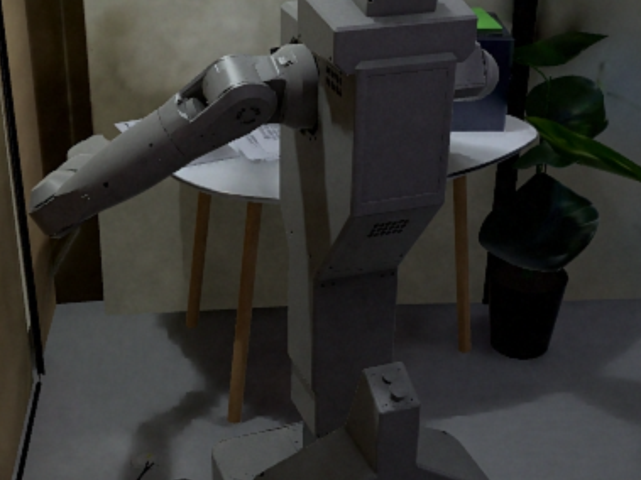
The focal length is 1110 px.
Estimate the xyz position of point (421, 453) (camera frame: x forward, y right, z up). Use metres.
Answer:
(2.244, 0.205, -0.432)

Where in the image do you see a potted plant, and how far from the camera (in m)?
(521, 318), 3.268 m

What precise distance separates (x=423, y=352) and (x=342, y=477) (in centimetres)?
123.2

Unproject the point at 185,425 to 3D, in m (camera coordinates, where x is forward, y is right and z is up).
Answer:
(3.041, -0.369, -0.505)

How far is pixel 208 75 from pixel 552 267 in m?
1.228

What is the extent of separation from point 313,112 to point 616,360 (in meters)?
1.736

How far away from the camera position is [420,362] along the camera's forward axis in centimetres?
333.5

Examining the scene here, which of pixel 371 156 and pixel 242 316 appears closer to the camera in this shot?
pixel 371 156

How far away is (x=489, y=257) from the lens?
3.561 metres

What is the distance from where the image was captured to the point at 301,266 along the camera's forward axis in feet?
7.326

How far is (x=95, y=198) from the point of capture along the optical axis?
2051 millimetres

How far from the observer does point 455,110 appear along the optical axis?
9.830 ft

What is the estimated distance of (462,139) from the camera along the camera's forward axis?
298.1 centimetres

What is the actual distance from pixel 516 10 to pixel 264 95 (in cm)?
143.7

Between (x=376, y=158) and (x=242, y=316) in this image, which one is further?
(x=242, y=316)

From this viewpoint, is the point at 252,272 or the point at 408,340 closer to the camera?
the point at 252,272

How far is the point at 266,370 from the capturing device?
10.756 feet

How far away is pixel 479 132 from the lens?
9.929 feet
